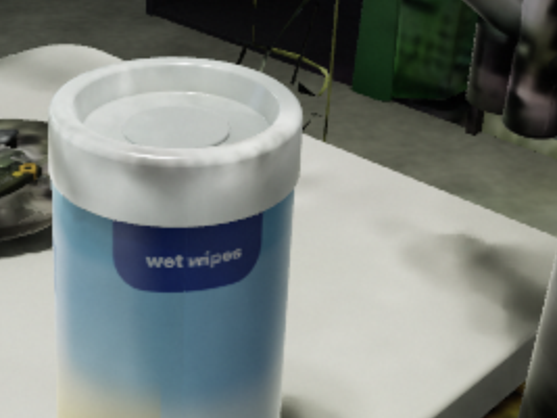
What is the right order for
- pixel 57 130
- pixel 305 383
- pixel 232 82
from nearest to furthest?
1. pixel 57 130
2. pixel 232 82
3. pixel 305 383

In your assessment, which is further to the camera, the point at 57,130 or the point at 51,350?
the point at 51,350

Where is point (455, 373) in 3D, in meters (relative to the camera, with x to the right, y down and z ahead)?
(0.106, 0.098, 0.668)

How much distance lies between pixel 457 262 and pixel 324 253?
9.4 cm

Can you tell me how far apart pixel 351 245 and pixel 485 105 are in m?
0.23

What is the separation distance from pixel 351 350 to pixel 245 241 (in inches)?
9.54

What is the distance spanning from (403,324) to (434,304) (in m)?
0.04

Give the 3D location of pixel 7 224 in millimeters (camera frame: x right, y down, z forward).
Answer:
(-179, 10, 740)

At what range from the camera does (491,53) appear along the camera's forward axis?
57.6 centimetres

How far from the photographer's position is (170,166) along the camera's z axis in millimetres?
429

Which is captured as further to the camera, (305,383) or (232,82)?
(305,383)

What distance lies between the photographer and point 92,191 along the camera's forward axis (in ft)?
1.45

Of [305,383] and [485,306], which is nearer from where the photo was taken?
[305,383]

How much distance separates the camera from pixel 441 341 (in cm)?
69.6

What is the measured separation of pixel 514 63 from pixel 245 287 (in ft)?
0.66

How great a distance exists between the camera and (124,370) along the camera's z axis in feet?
1.57

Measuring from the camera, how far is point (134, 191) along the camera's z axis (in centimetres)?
43.5

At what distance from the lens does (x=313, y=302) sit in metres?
0.73

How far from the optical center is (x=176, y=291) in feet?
1.50

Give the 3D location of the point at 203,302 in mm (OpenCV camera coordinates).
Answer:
(-31, 38, 463)

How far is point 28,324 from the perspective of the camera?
2.264 feet

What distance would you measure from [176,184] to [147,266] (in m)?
0.04

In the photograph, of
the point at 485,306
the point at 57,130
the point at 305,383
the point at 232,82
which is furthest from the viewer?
the point at 485,306
